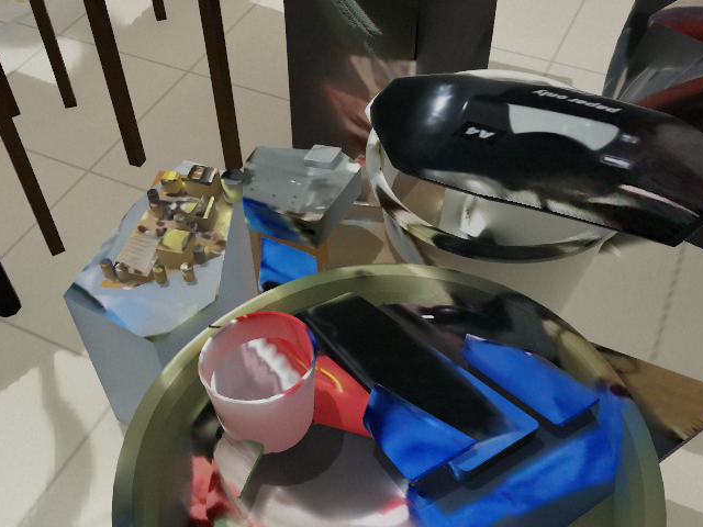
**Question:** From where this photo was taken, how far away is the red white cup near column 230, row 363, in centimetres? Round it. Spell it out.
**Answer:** seventy-three centimetres

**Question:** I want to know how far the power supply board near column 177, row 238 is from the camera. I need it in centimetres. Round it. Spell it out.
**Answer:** eighty-two centimetres

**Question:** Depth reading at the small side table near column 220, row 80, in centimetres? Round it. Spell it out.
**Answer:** one hundred fourteen centimetres

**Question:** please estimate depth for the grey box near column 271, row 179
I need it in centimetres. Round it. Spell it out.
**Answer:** eighty-seven centimetres

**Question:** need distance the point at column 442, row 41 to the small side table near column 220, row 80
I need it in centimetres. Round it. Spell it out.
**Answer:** thirty-two centimetres

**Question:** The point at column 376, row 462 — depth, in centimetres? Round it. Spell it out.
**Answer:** seventy-one centimetres

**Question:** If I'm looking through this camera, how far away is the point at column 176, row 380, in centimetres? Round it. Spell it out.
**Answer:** seventy-four centimetres

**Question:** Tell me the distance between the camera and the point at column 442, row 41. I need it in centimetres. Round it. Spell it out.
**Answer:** one hundred thirteen centimetres

